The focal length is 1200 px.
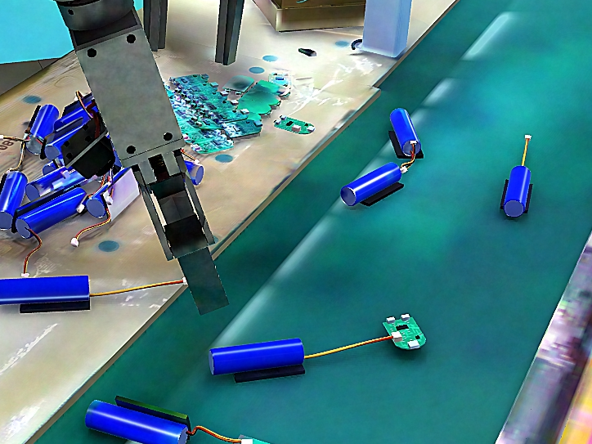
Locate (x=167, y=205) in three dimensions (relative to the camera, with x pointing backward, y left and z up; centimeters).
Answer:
(-80.7, 8.6, 1.1)

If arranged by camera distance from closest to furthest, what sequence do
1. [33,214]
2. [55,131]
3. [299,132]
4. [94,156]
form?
[94,156], [33,214], [55,131], [299,132]

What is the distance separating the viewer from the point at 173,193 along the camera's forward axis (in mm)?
811

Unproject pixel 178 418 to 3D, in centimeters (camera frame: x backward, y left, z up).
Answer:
(-79.8, 7.8, -13.1)

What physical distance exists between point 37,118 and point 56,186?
0.435 feet

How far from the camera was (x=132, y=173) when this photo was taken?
41.70 inches

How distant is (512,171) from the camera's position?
3.710 feet

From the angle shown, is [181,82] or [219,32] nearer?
[219,32]

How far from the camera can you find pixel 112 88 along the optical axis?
2.253ft

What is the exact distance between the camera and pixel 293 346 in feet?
2.870

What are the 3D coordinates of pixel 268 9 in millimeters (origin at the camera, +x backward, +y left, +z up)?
(-1420, 32, 251)

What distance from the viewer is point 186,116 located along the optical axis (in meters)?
1.204

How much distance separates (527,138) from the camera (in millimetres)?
1196

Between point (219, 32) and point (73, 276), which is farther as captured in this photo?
point (219, 32)

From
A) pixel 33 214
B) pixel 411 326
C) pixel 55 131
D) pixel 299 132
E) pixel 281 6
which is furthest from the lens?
pixel 281 6

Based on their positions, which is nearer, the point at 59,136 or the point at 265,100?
the point at 59,136

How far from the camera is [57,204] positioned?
1014 mm

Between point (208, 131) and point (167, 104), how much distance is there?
480mm

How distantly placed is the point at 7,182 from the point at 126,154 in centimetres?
36.0

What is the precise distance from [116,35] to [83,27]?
1.03 inches

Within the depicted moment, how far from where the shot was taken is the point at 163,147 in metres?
0.715

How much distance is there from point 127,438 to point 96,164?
0.626ft

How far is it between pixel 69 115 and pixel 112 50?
1.600 feet
